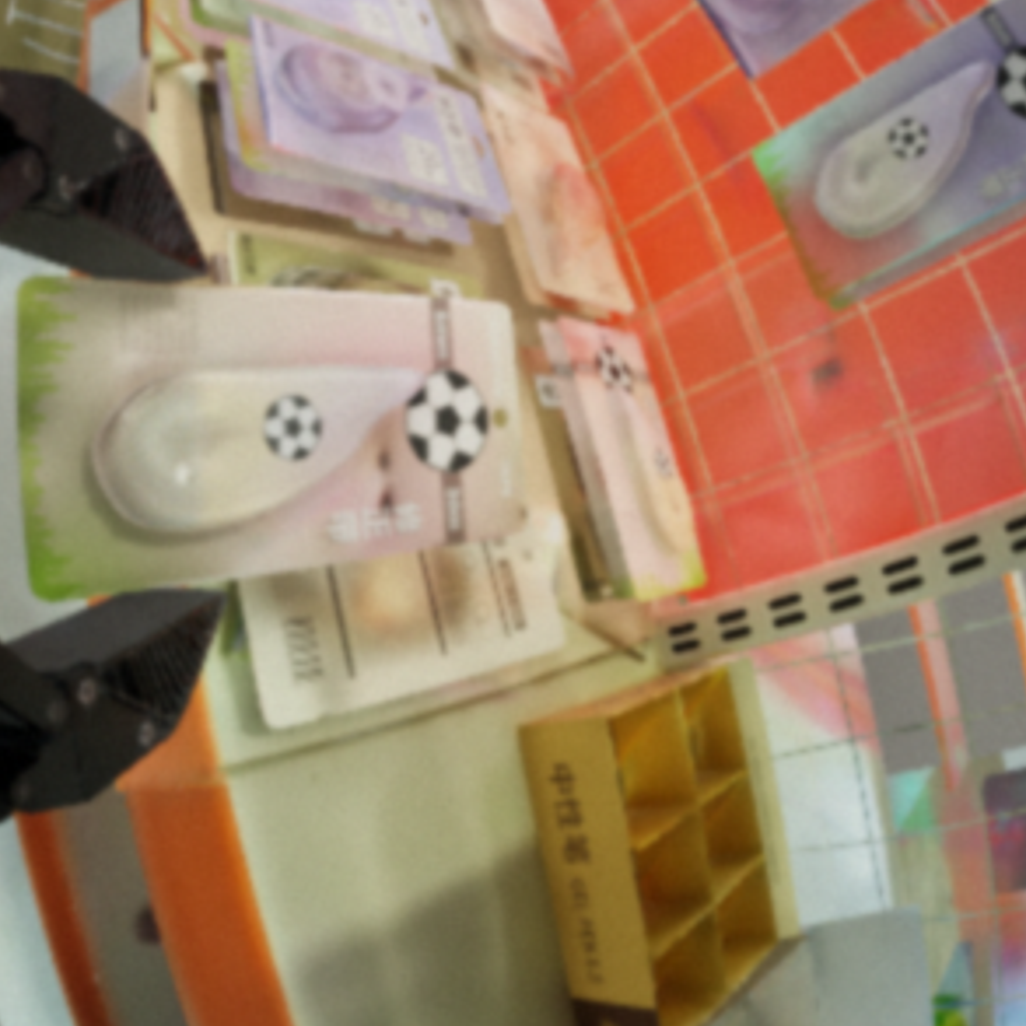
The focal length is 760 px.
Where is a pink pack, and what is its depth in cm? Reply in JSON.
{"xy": [274, 428], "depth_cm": 19.2}
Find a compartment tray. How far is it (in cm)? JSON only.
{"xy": [625, 880], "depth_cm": 26.9}
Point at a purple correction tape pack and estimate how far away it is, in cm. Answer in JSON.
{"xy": [435, 124], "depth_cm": 37.8}
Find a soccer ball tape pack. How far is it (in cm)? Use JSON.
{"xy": [887, 194], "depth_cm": 25.6}
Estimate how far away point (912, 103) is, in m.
0.24
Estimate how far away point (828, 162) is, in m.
0.28
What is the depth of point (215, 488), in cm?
18.1
